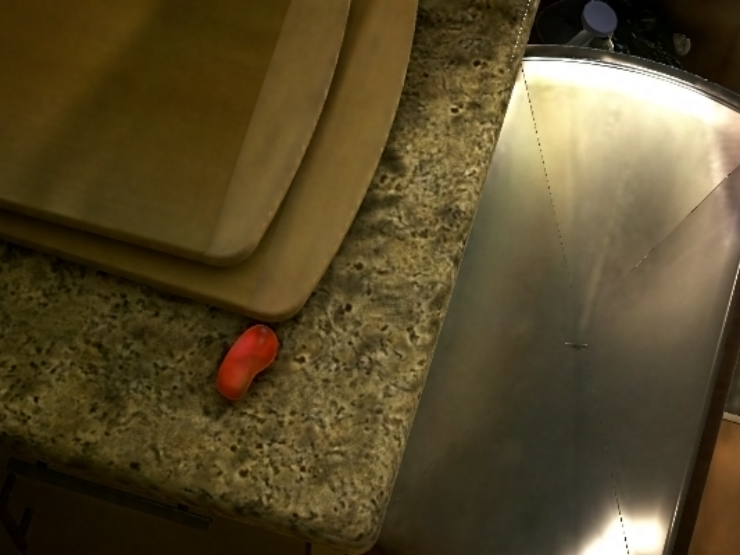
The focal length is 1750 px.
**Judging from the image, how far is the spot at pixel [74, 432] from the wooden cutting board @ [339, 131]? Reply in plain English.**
The Euclidean distance from the spot at pixel [74, 432] to the wooden cutting board @ [339, 131] measures 27.1 centimetres.

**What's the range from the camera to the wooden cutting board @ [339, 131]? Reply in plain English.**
The wooden cutting board @ [339, 131] appears at a camera distance of 119.7 centimetres.

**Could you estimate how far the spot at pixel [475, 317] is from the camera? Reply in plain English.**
The distance from the camera to the spot at pixel [475, 317] is 137.3 centimetres.

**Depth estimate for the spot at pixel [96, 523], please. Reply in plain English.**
Looking through the camera, the spot at pixel [96, 523] is about 146.6 centimetres away.

